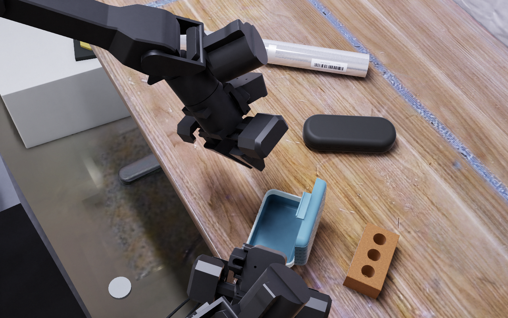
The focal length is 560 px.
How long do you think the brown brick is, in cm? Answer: About 10.3 cm.
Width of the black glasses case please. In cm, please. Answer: About 6.6 cm.
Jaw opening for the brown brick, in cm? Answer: About 5.3 cm.
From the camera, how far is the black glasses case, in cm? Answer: About 95.8 cm.
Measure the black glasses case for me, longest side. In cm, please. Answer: About 16.1 cm.
